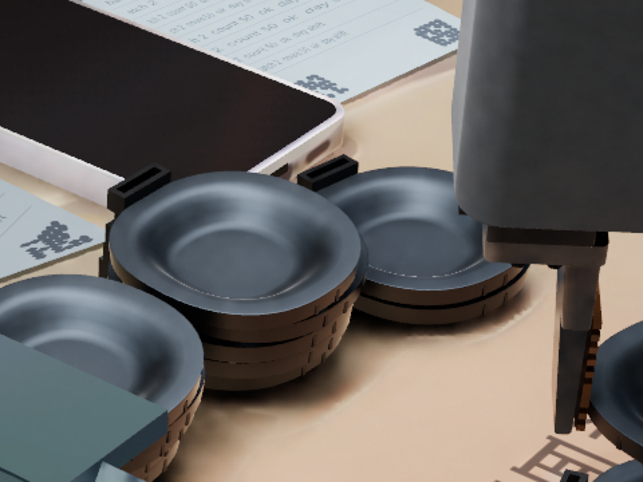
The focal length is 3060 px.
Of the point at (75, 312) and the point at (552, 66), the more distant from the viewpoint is the point at (75, 312).
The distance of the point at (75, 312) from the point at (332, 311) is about 7 cm.
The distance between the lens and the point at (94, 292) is 75 cm.
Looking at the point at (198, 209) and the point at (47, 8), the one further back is the point at (47, 8).
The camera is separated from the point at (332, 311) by 77 cm.
